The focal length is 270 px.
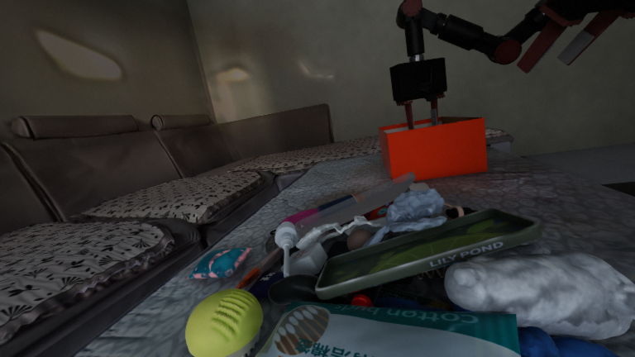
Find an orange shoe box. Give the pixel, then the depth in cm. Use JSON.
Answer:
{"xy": [431, 141], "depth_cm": 54.8}

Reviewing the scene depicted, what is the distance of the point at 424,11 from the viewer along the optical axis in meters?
0.72

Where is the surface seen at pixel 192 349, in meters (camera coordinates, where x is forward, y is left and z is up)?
(0.178, 0.082, -0.112)

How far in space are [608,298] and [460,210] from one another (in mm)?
201

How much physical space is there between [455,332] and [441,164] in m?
0.48

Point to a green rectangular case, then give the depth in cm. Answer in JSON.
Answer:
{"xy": [375, 268], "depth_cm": 20.8}

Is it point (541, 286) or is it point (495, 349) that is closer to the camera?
point (495, 349)

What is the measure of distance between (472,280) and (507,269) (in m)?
0.02

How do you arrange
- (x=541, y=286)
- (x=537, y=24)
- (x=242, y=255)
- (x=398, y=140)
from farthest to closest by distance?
(x=537, y=24) > (x=398, y=140) > (x=242, y=255) > (x=541, y=286)

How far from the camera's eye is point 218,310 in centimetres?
18.6

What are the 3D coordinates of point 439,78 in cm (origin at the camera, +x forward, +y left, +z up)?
(72.6, -32.5, 26.5)

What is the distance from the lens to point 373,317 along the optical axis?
0.501 ft

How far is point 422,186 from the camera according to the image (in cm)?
33.2

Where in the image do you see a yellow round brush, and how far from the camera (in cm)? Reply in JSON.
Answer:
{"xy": [226, 319], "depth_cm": 18.1}

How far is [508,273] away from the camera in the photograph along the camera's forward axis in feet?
0.47

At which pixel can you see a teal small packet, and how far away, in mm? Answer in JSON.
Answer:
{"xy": [224, 257], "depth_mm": 314}

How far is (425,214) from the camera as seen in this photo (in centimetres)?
25.7

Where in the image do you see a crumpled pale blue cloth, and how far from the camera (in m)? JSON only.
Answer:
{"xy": [422, 206], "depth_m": 0.266}

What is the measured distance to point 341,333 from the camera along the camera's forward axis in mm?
145

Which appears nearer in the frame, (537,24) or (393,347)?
(393,347)

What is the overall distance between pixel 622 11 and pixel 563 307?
40.2 centimetres

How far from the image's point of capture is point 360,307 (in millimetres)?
168
